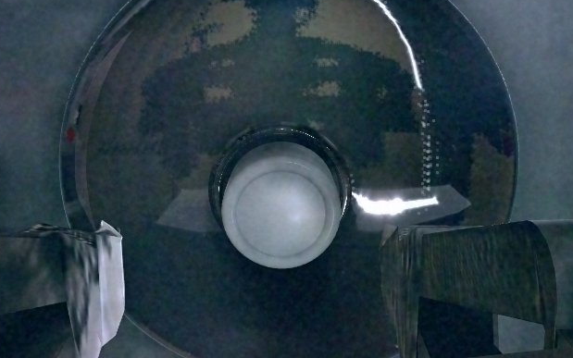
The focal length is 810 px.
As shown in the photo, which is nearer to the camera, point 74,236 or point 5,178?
point 74,236

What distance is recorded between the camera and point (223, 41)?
0.183 m

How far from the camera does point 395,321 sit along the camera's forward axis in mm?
139

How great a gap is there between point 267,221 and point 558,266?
0.106 meters

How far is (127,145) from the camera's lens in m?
0.190

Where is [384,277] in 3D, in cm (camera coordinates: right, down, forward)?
(1.7, 1.7, 14.3)

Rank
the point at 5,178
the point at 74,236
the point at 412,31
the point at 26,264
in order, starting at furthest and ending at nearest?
the point at 5,178, the point at 412,31, the point at 74,236, the point at 26,264

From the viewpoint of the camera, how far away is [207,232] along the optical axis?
19.5 centimetres

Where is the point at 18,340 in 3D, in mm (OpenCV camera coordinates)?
(-42, 25, 126)

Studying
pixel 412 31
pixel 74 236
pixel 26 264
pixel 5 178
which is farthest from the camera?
pixel 5 178

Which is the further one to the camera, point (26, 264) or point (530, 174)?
point (530, 174)

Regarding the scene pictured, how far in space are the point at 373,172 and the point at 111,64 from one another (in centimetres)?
6.6

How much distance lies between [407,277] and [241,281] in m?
0.078

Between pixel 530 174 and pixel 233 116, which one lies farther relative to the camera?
pixel 530 174

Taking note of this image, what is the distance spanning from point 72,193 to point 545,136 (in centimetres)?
11.9

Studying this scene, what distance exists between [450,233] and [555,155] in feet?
0.359

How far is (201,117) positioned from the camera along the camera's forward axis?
18.7 centimetres

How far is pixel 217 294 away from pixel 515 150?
8.1 centimetres

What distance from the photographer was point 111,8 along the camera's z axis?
19.4cm

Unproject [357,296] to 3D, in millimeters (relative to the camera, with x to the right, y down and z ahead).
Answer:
(18, 29, 201)

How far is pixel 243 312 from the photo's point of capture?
202 mm

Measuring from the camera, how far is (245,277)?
19.9 cm

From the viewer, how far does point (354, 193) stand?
0.192 metres
